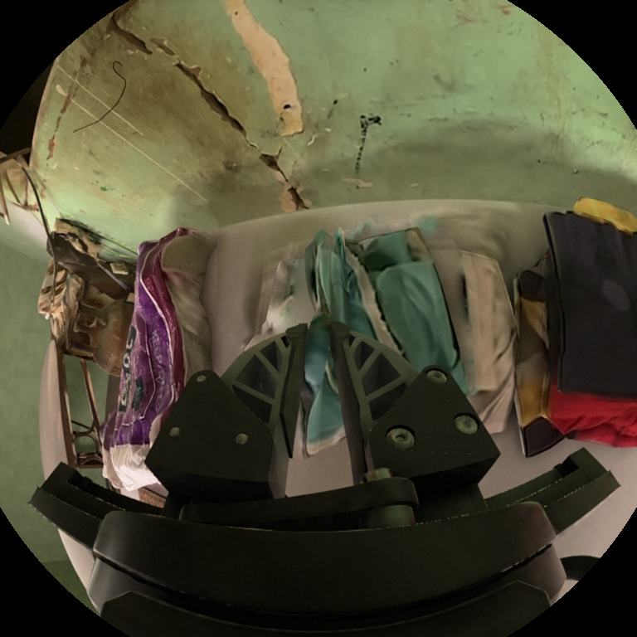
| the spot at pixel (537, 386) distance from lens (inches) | 5.4 |
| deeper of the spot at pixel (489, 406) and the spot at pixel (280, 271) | spot at pixel (280, 271) |
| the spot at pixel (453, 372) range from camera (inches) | 6.1 |
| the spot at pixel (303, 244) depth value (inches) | 11.0 |
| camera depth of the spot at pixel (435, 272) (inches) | 7.0 |
